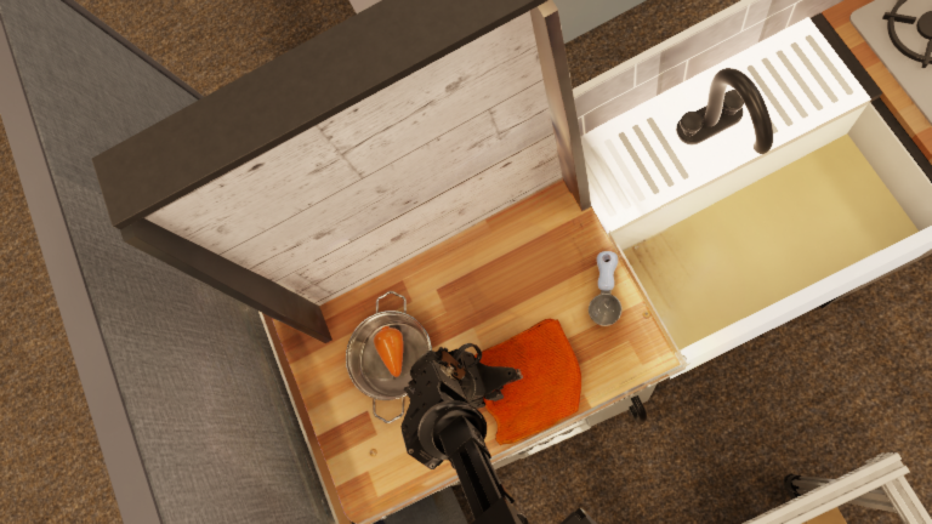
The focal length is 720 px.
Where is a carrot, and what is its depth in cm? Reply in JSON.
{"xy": [392, 358], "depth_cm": 78.9}
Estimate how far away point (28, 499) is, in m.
1.441
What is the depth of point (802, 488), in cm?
108.3
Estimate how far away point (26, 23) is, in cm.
77.0
